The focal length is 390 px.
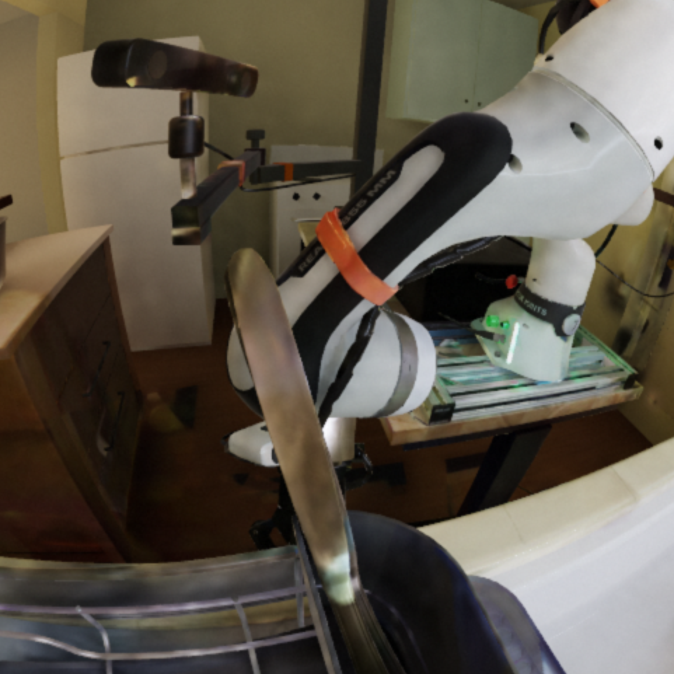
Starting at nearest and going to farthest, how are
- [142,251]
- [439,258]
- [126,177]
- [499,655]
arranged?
[499,655] → [439,258] → [126,177] → [142,251]

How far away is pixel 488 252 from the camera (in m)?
0.788

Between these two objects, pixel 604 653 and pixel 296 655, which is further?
pixel 604 653

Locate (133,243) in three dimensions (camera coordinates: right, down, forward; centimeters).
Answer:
(-103.6, -48.7, 179.8)

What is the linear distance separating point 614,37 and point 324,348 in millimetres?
263

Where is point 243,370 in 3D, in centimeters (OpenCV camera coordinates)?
(-6.4, 2.2, 26.1)

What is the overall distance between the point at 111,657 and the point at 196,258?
1972 millimetres

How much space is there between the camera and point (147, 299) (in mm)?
1963

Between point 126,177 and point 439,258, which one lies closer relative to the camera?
point 439,258

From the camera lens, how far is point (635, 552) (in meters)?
0.330

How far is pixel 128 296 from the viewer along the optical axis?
1924 millimetres

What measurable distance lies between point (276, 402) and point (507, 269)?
0.693 m

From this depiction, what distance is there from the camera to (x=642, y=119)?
0.480 feet

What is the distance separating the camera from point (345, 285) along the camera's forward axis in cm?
21.8

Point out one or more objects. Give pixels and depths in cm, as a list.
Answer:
- metal utensil [285, 390]: 13.9 cm
- dish rack [219, 575]: 15.6 cm

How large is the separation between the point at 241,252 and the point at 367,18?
0.737 metres

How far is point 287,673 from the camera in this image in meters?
0.162

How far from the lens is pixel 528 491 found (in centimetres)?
139.7
